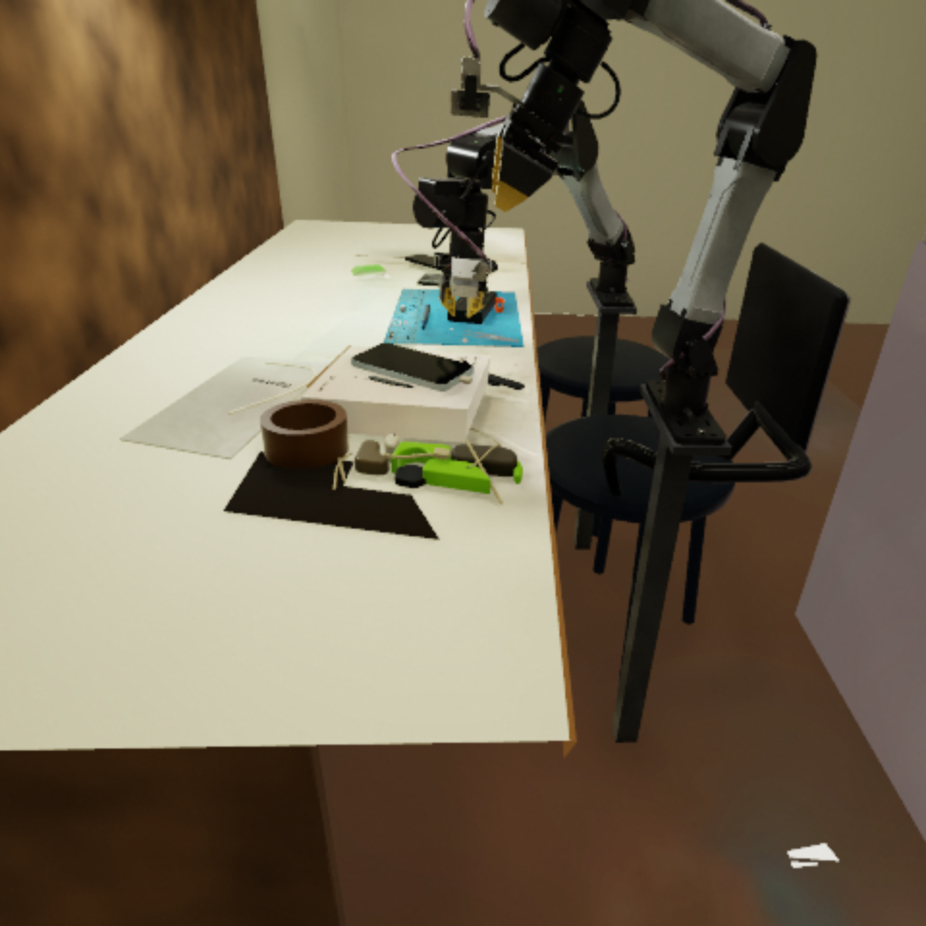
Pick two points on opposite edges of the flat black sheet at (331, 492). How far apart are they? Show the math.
Actual span ≈ 20.4 cm
Endpoints: (241, 481), (416, 504)
Apparent span = √((416 − 241)² + (504 − 481)²) = 177 px
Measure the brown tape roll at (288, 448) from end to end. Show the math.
Actual span ≈ 9.5 cm
Endpoints: (262, 434), (347, 434)
Apparent span = 347 − 262 = 85 px
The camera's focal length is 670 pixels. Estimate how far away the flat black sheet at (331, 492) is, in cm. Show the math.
Depth = focal length × actual span ÷ apparent span = 670 × 20.4 ÷ 177 = 77.2 cm
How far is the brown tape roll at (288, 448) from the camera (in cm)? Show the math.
Depth = focal length × actual span ÷ apparent span = 670 × 9.5 ÷ 85 = 74.9 cm
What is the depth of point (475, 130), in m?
1.073
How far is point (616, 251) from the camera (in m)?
1.423
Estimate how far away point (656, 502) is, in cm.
104.4
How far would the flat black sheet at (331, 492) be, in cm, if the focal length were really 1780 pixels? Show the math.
Depth = focal length × actual span ÷ apparent span = 1780 × 20.4 ÷ 177 = 205.2 cm
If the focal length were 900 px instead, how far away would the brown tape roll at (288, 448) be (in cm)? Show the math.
Depth = focal length × actual span ÷ apparent span = 900 × 9.5 ÷ 85 = 100.6 cm
